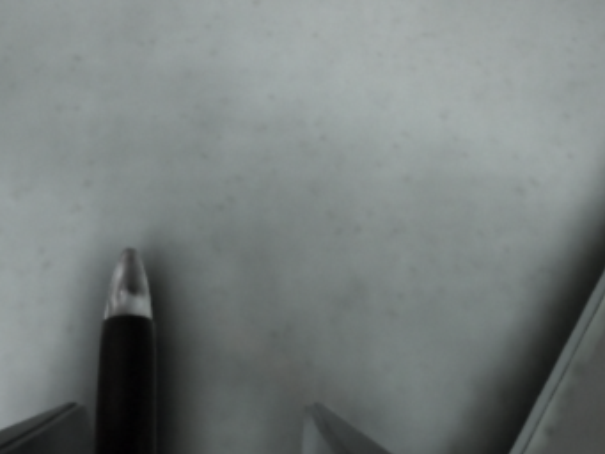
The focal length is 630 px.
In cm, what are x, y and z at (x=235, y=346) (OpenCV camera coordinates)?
(-1.4, 2.5, 13.2)

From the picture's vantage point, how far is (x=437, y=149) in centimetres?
15.8

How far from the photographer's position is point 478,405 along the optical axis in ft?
0.431

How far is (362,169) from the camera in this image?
0.154 meters

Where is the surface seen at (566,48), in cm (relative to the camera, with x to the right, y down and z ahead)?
(7.1, -4.8, 17.6)

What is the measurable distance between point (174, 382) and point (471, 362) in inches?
2.43

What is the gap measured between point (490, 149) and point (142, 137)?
0.282ft

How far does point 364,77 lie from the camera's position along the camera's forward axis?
0.545 feet

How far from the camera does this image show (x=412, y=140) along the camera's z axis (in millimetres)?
158

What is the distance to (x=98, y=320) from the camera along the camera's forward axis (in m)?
0.132

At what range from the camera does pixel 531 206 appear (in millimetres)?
153

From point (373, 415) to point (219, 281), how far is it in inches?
1.68

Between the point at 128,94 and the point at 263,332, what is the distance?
71 mm

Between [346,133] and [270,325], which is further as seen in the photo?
[346,133]

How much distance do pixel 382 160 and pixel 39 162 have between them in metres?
0.083

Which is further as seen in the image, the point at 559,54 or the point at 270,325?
the point at 559,54

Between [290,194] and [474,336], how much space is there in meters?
0.051

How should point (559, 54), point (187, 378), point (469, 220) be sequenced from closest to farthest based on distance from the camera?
point (187, 378)
point (469, 220)
point (559, 54)

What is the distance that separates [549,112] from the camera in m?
0.166

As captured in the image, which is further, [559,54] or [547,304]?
[559,54]

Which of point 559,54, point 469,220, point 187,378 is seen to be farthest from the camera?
point 559,54

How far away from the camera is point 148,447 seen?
11.3cm

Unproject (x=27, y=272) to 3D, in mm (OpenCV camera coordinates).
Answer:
(-61, 10, 135)
